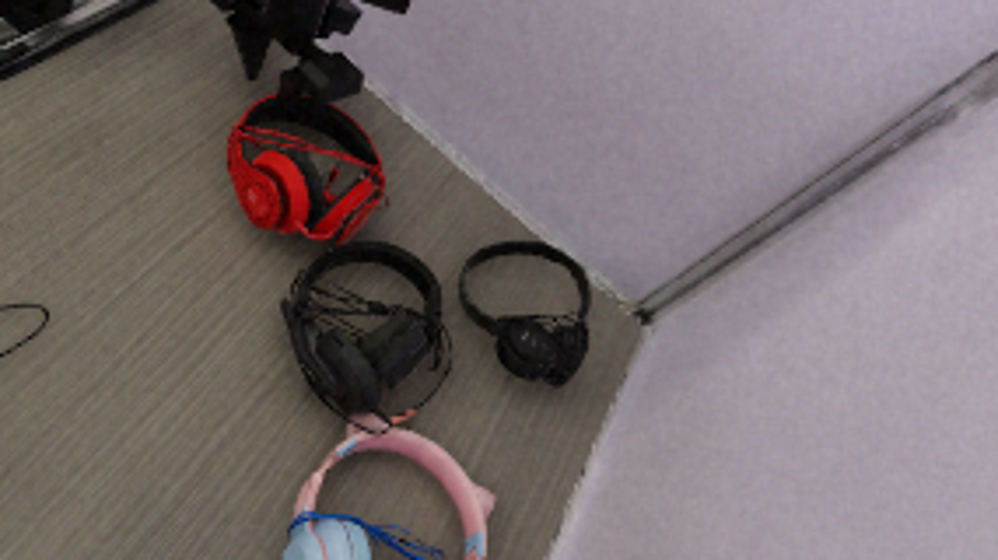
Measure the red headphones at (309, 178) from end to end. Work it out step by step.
Actual size ≈ 17.6 cm
Endpoints: (245, 114), (360, 229)
Apparent size = √((360 − 245)² + (229 − 114)²) = 163 px
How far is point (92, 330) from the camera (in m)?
0.726
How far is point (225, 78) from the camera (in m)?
0.953
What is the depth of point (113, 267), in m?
0.766
